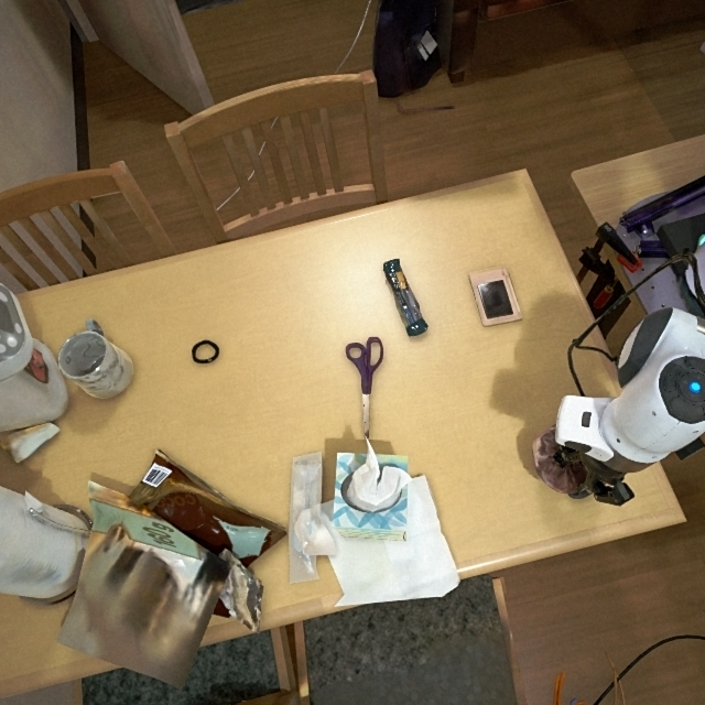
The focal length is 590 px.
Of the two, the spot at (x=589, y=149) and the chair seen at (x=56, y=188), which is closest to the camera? the chair seen at (x=56, y=188)
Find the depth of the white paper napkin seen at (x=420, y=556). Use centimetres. around 96.7 cm
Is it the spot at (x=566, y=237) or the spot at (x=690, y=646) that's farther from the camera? the spot at (x=566, y=237)
